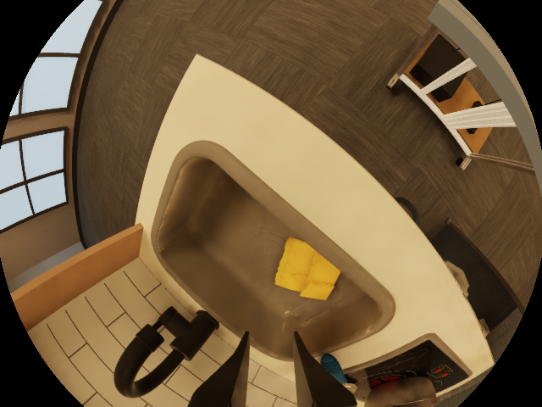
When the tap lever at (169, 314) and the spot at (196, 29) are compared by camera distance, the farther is the spot at (196, 29).
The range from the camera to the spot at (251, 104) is 4.5 inches.
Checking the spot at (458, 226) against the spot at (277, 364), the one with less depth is the spot at (277, 364).
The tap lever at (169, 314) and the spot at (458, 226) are 43.0 inches apart.
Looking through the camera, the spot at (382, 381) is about 5.8 inches away.
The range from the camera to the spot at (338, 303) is 8.2 inches.
